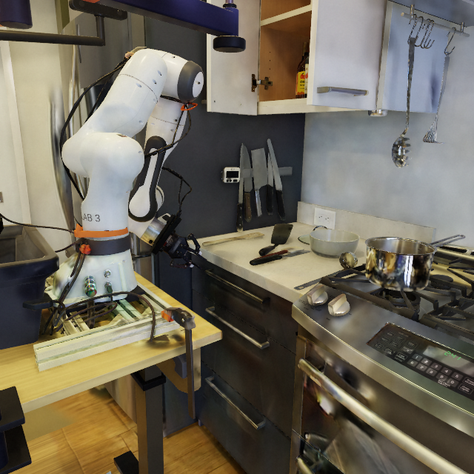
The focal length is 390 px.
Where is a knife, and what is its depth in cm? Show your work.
Location: (279, 201)
Endpoints: (271, 143), (283, 220)
Apparent size = √((283 - 271)² + (220 - 143)²) = 78 px
Physical size ≈ 36.4 cm
Distance = focal length · physical size / apparent size = 390 · 36.4 / 78 = 182.0 cm
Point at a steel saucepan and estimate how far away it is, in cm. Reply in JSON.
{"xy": [383, 253], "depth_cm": 97.4}
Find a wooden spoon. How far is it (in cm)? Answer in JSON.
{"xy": [224, 240], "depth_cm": 154.9}
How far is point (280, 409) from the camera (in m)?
1.26
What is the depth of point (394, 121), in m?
1.47
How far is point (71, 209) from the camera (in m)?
2.52
